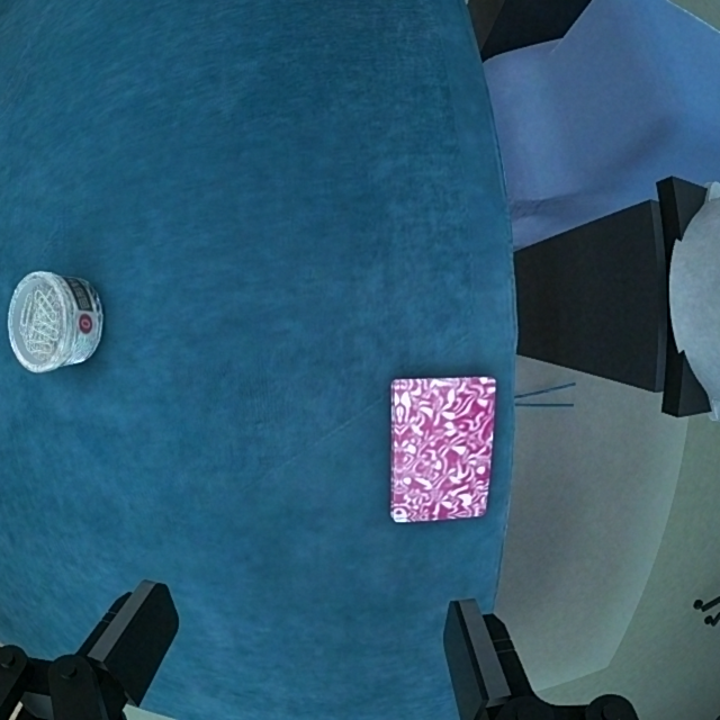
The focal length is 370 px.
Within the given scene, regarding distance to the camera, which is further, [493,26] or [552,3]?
[493,26]

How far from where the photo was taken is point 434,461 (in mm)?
204

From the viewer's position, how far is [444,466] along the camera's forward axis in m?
0.20

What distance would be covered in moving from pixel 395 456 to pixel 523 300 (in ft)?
1.09

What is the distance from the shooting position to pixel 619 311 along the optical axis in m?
0.25

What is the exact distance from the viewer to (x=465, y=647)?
0.07 m

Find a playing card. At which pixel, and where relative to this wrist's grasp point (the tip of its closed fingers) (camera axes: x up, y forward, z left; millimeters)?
[457,429], offset (38, 105, -71)

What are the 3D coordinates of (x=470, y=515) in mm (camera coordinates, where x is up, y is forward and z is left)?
(-95, 208, -68)

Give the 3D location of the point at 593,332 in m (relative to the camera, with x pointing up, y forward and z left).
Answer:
(0.025, 0.291, -0.211)

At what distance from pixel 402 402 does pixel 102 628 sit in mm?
171

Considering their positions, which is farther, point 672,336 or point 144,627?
point 672,336

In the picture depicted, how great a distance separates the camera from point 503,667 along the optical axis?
63 mm

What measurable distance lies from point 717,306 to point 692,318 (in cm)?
2.2

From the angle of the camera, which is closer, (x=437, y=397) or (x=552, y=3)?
(x=437, y=397)

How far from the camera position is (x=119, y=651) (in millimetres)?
58

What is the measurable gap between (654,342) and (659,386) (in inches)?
1.27

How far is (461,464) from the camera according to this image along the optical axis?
20.4 centimetres

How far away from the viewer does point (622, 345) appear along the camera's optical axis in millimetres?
249
